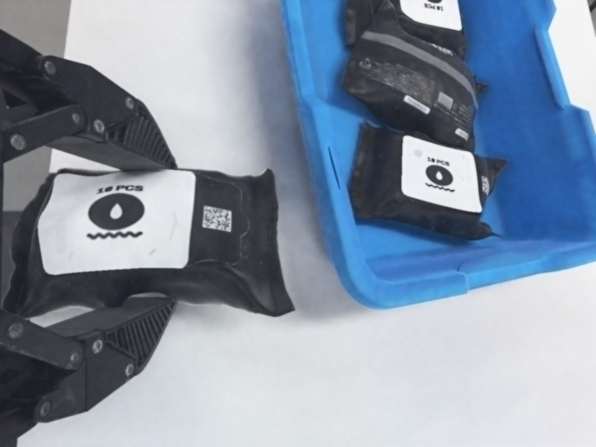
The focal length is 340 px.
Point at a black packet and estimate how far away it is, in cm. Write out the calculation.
Location: (58, 237)
Edges: (10, 243), (277, 241)
Apparent size = √((277 − 10)² + (243 − 241)²) = 267 px
Actual size ≈ 12.5 cm
Distance = focal length × actual size / apparent size = 340 × 12.5 / 267 = 15.9 cm
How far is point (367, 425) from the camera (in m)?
0.243
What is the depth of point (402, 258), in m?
0.262
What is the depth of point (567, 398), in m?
0.311
